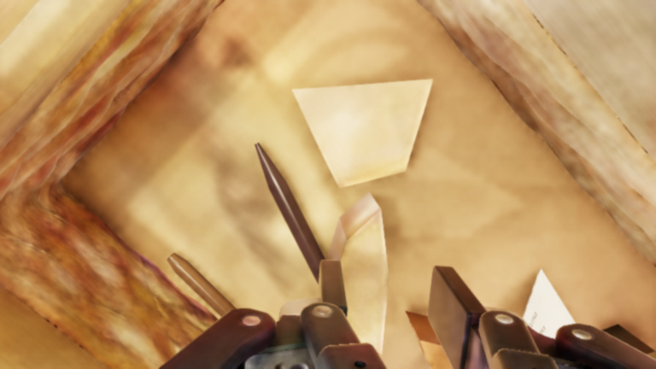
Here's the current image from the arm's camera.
The camera's distance to the spot at pixel (503, 106) comes out to 20.7 cm.
The estimated depth of the dark pen seen at (299, 229) from the camera is 20.3 cm.
Weighing the spot at pixel (49, 227) against the brown pen seen at (204, 285) for camera distance, the nearer is the spot at pixel (49, 227).
The spot at pixel (125, 5) sits 12.7 cm from the camera.
